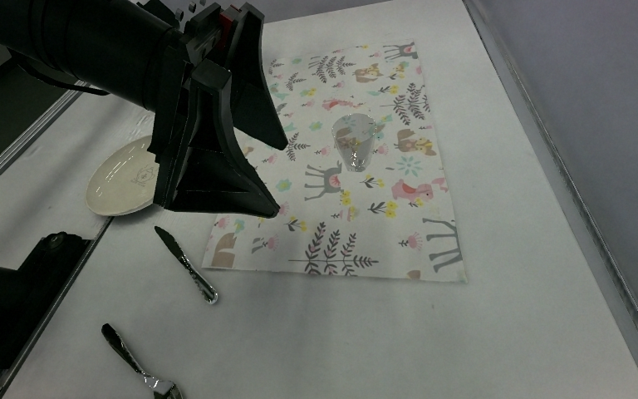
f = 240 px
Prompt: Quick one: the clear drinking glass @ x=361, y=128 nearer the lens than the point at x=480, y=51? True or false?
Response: True

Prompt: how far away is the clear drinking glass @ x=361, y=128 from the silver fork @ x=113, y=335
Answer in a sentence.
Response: A straight line from the silver fork @ x=113, y=335 to the clear drinking glass @ x=361, y=128 would be 44.7 centimetres long.

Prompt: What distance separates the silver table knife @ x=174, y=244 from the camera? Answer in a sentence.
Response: The range from the camera to the silver table knife @ x=174, y=244 is 37.3 centimetres.

